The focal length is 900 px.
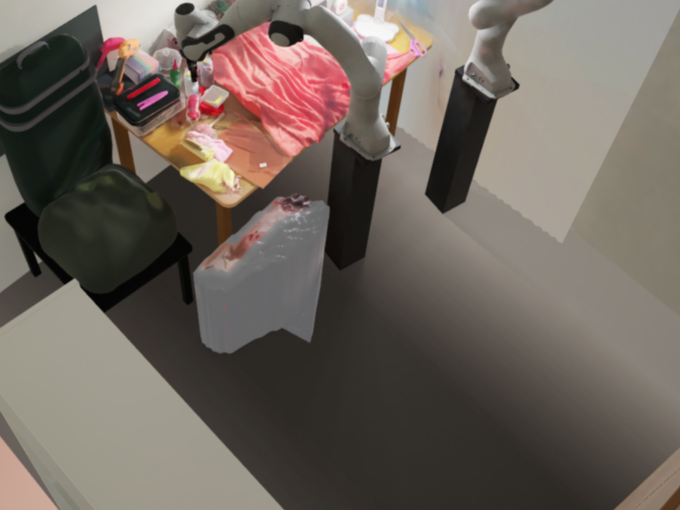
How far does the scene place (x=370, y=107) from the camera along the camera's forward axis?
3257 mm

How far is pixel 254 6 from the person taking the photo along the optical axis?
9.882 feet

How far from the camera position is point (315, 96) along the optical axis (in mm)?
3587

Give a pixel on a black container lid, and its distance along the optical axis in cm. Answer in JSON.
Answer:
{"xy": [159, 106], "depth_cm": 346.6}

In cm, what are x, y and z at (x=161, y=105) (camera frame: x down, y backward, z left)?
(-57.7, -347.1, 68.8)

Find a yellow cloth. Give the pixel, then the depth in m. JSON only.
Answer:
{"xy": [209, 171], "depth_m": 3.373}

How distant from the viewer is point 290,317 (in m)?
3.906

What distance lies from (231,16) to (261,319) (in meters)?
1.270

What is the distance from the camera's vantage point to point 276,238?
3.491 metres

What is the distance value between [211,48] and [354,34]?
518mm

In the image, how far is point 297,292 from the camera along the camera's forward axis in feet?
12.387

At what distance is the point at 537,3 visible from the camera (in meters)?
3.135

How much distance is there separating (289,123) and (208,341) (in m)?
0.980

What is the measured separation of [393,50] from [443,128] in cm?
40.6

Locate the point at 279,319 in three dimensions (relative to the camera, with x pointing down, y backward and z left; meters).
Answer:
(0.276, -3.839, 0.257)

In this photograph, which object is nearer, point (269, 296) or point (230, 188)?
point (230, 188)

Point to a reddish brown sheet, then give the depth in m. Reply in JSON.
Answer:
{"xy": [238, 135], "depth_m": 3.524}

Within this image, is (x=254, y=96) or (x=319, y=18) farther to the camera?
(x=254, y=96)

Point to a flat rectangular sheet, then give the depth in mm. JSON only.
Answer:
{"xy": [267, 151], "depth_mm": 3489}

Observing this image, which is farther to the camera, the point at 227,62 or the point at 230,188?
the point at 227,62

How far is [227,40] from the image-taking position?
10.272 ft
